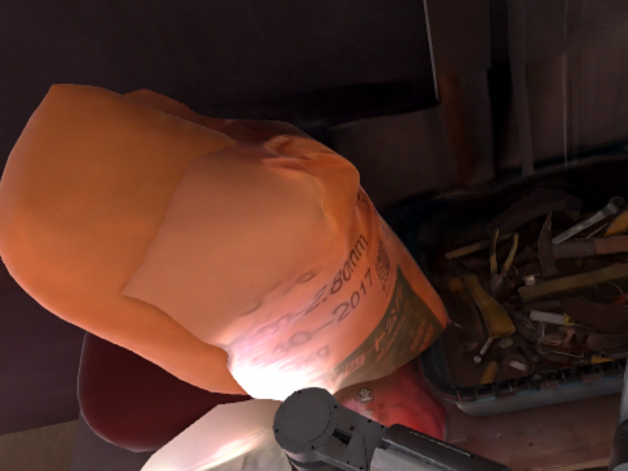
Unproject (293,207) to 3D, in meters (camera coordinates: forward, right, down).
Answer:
(0.711, -0.023, -0.032)

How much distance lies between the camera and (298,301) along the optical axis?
730 millimetres

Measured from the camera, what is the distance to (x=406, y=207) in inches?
47.98

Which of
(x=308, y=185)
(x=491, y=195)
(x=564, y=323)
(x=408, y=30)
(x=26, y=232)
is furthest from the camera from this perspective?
(x=491, y=195)

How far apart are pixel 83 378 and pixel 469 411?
2.287 ft

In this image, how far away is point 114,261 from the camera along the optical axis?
679mm

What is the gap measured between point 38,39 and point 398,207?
0.69 m

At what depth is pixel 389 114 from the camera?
3.357 ft

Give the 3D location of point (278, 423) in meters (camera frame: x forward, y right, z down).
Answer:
(0.668, -0.039, 0.203)

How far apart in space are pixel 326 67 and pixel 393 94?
0.13 metres

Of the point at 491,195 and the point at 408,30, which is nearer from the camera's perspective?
the point at 408,30

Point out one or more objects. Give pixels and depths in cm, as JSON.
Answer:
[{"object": "reddish brown flat blade", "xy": [622, 325], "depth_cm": 100.6}, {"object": "yellow handled pliers", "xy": [496, 278], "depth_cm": 114.4}, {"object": "orange sack", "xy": [255, 208], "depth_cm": 71.2}]

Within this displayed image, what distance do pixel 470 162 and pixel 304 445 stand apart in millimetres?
668

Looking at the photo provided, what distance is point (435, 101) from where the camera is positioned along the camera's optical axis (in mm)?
1007

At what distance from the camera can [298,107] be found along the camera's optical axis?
3.565 feet

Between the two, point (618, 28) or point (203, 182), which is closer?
point (203, 182)

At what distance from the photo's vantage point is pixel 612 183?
112.6cm

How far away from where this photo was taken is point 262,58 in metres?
1.00
